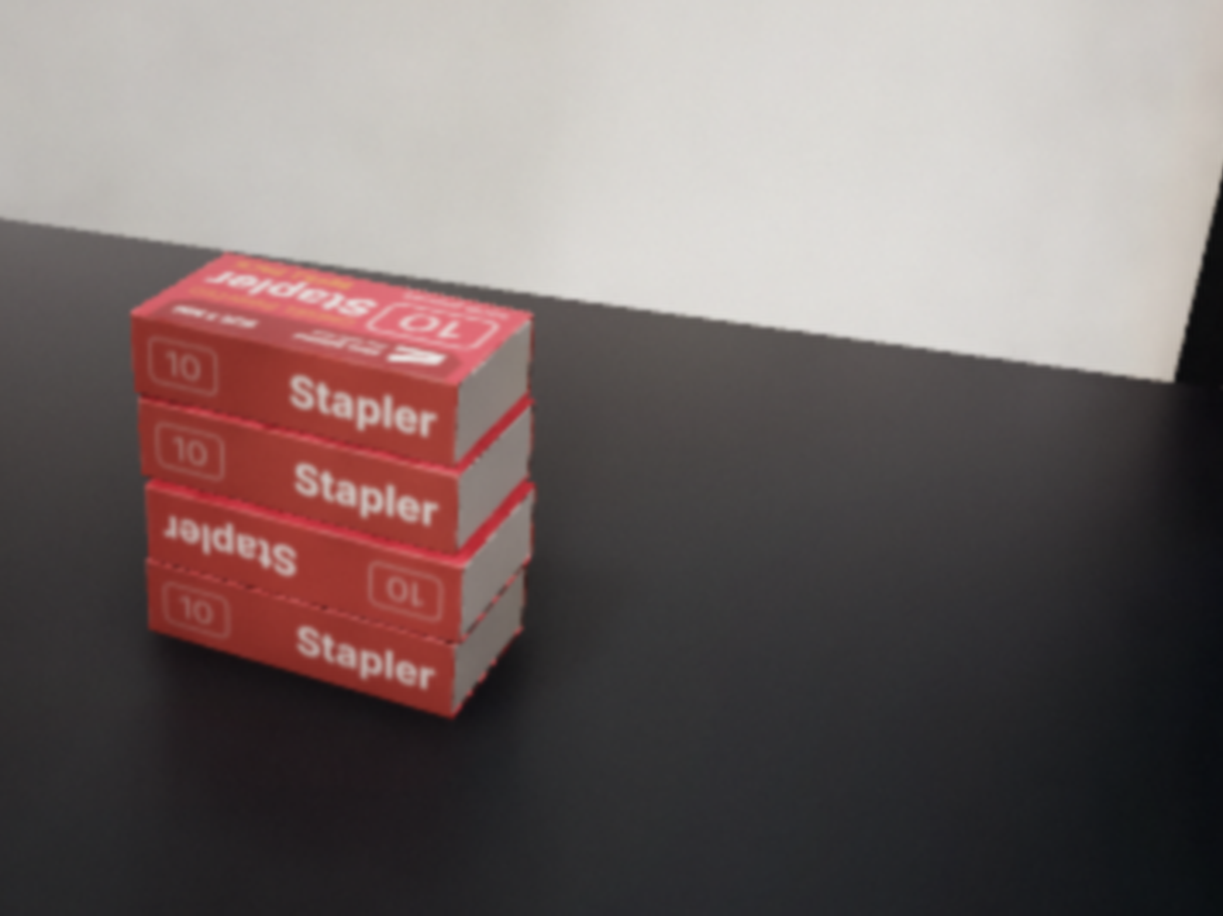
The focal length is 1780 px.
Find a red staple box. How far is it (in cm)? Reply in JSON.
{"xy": [329, 335], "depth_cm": 24.4}
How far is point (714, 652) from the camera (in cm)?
27.1
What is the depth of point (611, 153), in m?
0.395
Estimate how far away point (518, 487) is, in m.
0.260
